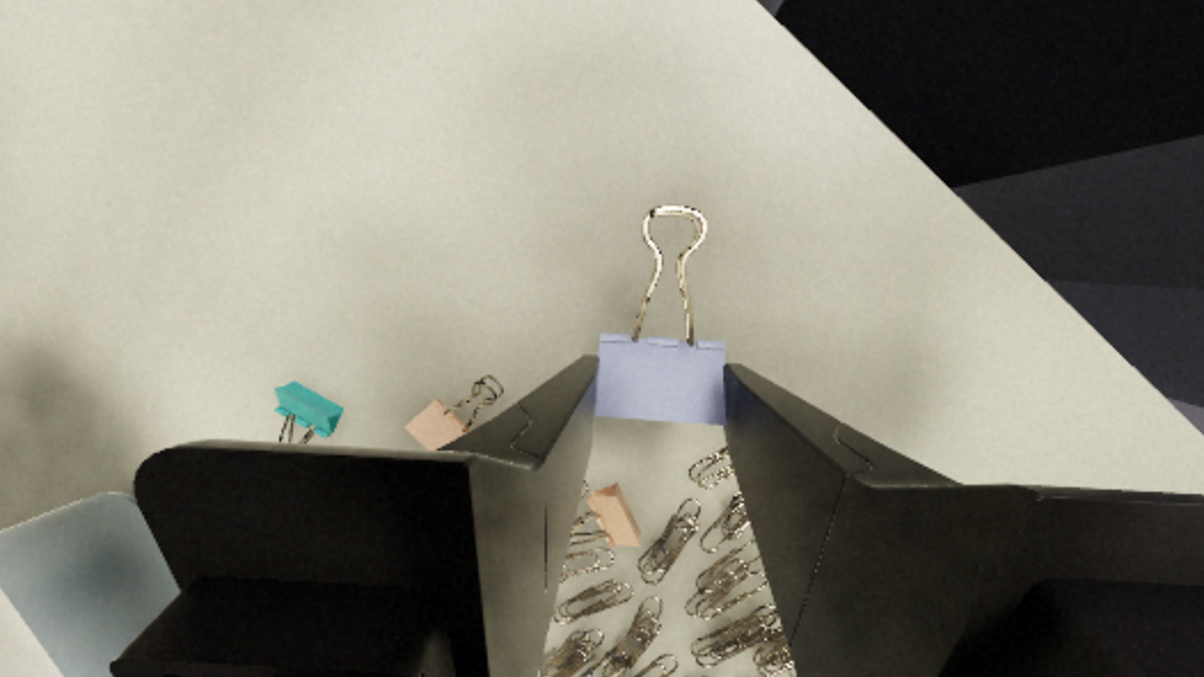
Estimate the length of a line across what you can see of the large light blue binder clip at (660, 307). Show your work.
Actual span ≈ 5.2 cm
Opposite edges: (660, 206), (660, 420)
Span in pixels = 420 - 206 = 214 px
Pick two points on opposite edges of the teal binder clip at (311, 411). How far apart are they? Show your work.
Actual span ≈ 2.4 cm
Opposite edges: (274, 411), (342, 411)
Span in pixels = 342 - 274 = 68 px
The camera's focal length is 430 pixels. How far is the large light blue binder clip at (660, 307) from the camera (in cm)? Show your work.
Depth = focal length · actual span / span in pixels = 430 · 5.2 / 214 = 10.4 cm
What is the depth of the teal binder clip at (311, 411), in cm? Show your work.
Depth = focal length · actual span / span in pixels = 430 · 2.4 / 68 = 15.2 cm
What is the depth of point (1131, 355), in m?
0.331
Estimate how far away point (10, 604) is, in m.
0.120
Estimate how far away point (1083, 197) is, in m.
0.363
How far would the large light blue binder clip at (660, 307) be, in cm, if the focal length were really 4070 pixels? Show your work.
Depth = focal length · actual span / span in pixels = 4070 · 5.2 / 214 = 98.9 cm
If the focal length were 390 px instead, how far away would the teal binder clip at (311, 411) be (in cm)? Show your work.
Depth = focal length · actual span / span in pixels = 390 · 2.4 / 68 = 13.8 cm
